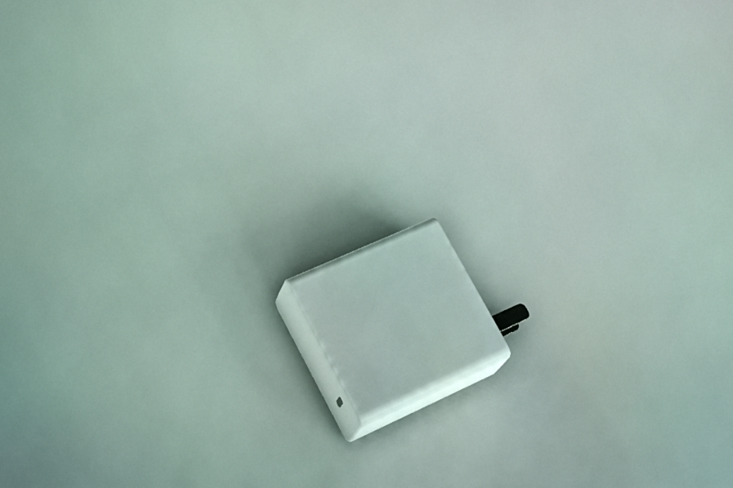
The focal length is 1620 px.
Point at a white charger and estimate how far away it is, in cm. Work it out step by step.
Pixel: (368, 359)
Edges: (307, 366), (474, 286)
Span in the image = √((474 − 307)² + (366 − 286)²) = 185 px
Physical span ≈ 6.6 cm
Distance = focal length × physical span ÷ span in the image = 1620 × 6.6 ÷ 185 = 57.8 cm
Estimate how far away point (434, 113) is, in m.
0.630
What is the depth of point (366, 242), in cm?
60.2
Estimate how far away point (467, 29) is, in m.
0.649
